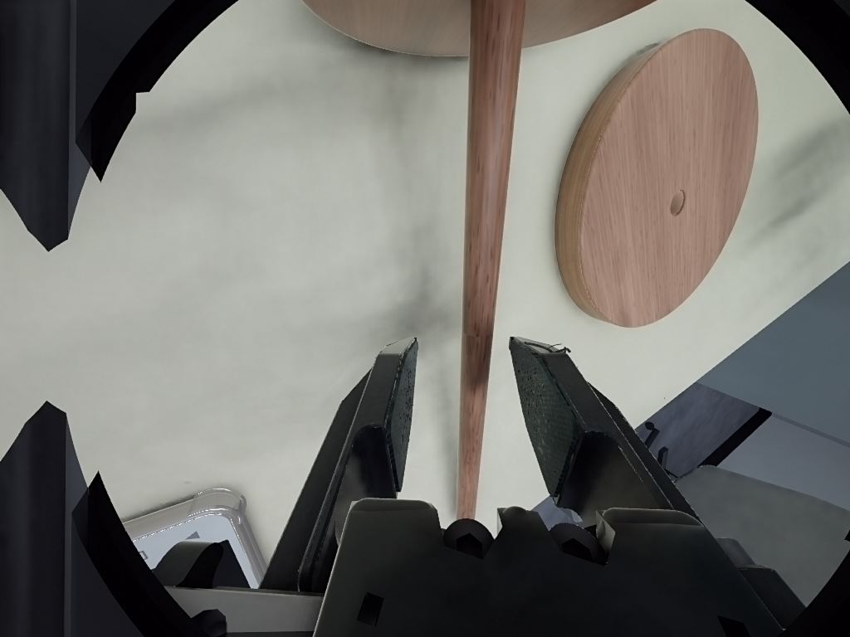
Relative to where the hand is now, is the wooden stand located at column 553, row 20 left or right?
right
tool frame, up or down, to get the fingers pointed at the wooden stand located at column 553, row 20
up
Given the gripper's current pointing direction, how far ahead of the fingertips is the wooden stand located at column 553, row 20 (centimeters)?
1.5
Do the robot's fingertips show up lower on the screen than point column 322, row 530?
no
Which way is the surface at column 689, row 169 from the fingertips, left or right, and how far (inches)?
4.7 to the right
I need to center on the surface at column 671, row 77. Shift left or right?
right
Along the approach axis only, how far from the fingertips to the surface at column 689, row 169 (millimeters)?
79
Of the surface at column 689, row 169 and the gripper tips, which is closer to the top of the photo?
the surface at column 689, row 169
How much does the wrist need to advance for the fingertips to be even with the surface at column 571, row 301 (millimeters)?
61
